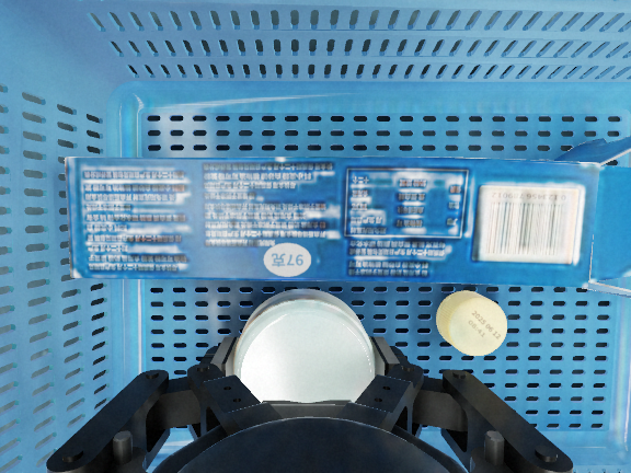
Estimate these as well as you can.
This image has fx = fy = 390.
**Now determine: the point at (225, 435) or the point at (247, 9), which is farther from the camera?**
the point at (247, 9)

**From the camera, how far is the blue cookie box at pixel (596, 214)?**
15.9 cm

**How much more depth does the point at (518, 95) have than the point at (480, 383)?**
5.9 cm

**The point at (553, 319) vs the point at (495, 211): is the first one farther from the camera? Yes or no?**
yes

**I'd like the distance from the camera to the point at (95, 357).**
18.4 cm

